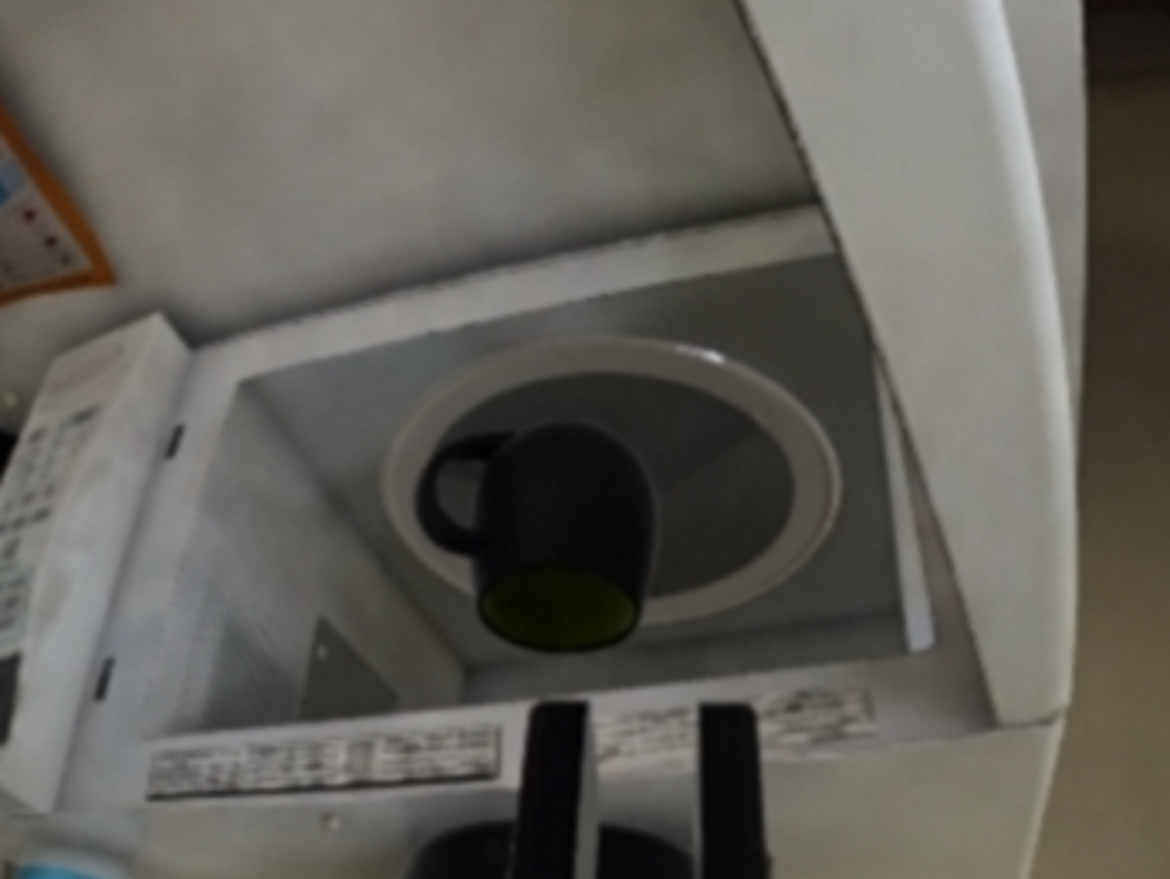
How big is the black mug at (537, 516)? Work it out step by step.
Physical size ≈ 12.7 cm
Endpoints: (521, 429), (564, 655)
Apparent size = √((564 - 521)² + (655 - 429)²) = 230 px
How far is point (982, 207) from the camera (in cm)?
16.9
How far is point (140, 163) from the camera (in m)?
0.489
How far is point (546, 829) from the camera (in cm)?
11.2
